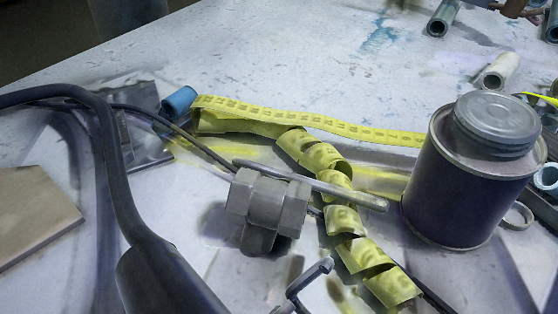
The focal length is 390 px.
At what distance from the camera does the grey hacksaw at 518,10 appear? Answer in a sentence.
The grey hacksaw at 518,10 lies at roughly 0.404 m from the camera.
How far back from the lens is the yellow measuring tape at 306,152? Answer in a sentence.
Seen from the camera, the yellow measuring tape at 306,152 lies at a depth of 0.296 m.
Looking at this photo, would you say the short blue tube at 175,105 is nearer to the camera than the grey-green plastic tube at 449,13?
yes
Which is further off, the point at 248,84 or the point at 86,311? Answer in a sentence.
Between the point at 248,84 and the point at 86,311, the object deeper in the scene is the point at 248,84.
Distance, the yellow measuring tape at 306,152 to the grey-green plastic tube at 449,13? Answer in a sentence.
The distance from the yellow measuring tape at 306,152 to the grey-green plastic tube at 449,13 is 0.291 m.
